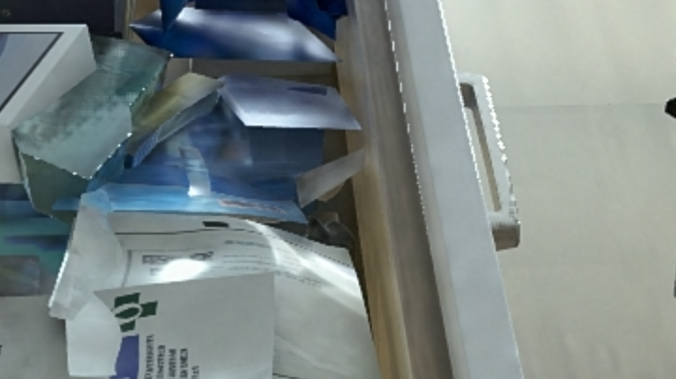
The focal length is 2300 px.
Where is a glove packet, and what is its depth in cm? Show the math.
Position in the image: (96, 265)
Opposite edges: (69, 251), (117, 264)
Apparent span = sqrt((117 - 69)**2 + (264 - 251)**2) = 50 px
True span ~ 2.0 cm
Distance from the camera = focal length * true span / apparent span = 2300 * 2.0 / 50 = 92.0 cm
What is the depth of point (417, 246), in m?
0.907
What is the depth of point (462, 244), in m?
0.856
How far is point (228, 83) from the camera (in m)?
1.130
